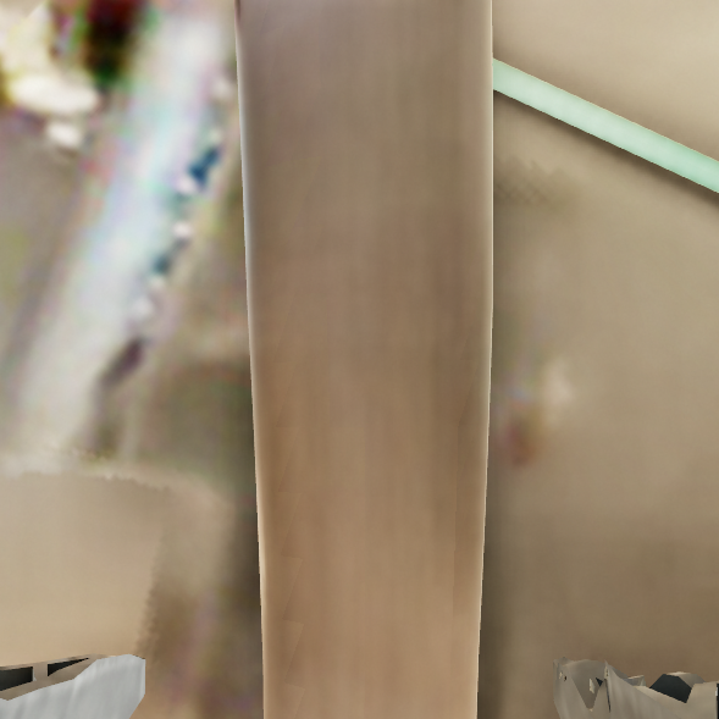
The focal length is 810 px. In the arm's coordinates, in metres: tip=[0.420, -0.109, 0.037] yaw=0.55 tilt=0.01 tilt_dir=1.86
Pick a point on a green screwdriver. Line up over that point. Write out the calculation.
Green screwdriver: pixel (667, 148)
Going straight down, the gripper lands at: (355, 629)
Offset right in the picture ≈ 0.046 m
Offset up in the picture ≈ 0.071 m
Picture right, in the arm's axes = (cos(yaw), sin(yaw)) = (cos(0.55), sin(0.55)) = (0.853, 0.523)
Picture up, in the arm's axes = (-sin(yaw), cos(yaw)) = (-0.523, 0.853)
Move = offset right × picture right + offset up × picture up = 0.046 × (0.853, 0.523) + 0.071 × (-0.523, 0.853) = (0.002, 0.085) m
Goal = tip + move = (0.420, -0.109) + (0.002, 0.085) = (0.422, -0.024) m
Distance to move = √(0.002² + 0.085²) = 0.085 m
Already lined up (within 0.02 m)? 0.085 ≥ 0.02, so no
